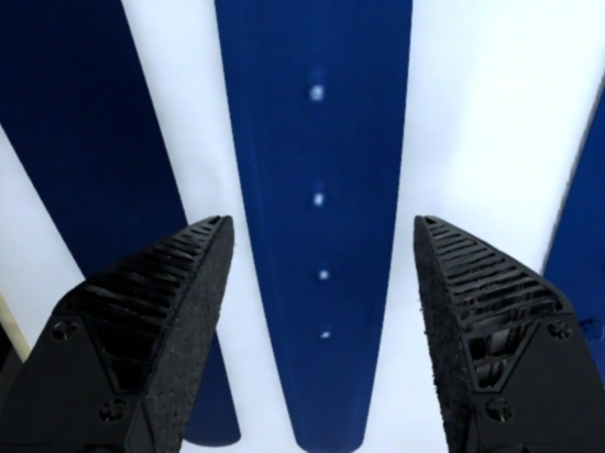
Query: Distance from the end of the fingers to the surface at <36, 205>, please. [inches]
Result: 3.5
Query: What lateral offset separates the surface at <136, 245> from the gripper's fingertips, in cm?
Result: left 6.1
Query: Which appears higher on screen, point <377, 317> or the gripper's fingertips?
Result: the gripper's fingertips
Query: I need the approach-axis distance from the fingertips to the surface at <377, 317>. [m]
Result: 0.018
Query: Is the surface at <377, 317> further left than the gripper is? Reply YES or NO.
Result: NO
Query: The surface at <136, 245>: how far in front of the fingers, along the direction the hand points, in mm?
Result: 9
